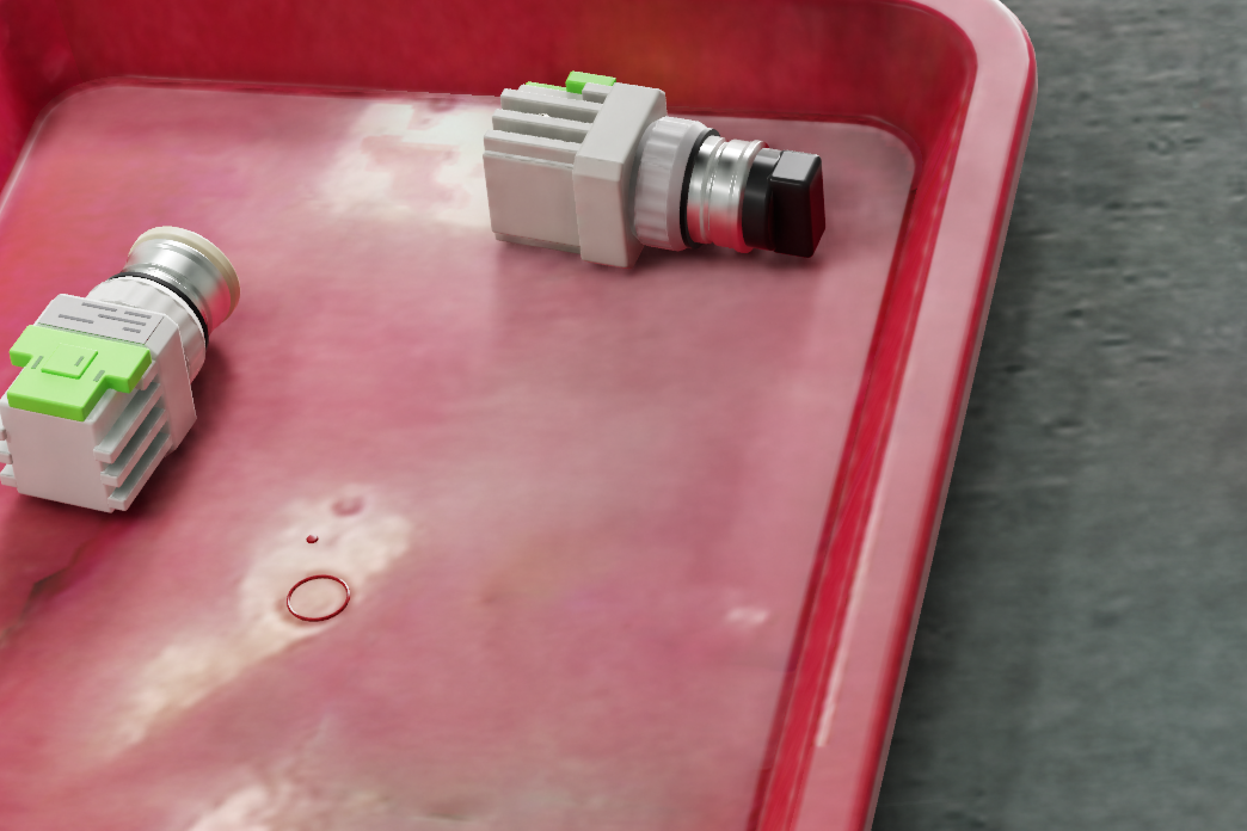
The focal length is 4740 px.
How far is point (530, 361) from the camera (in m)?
1.00
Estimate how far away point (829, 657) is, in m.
0.89
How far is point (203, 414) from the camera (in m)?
1.00
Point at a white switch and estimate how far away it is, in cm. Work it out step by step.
Pixel: (570, 159)
Edge pixels: (483, 141), (825, 224)
Size in pixels = sqrt((825 - 483)**2 + (224 - 141)**2) = 352 px
Physical size ~ 7.5 cm
Distance = focal length * physical size / size in pixels = 4740 * 7.5 / 352 = 101.0 cm
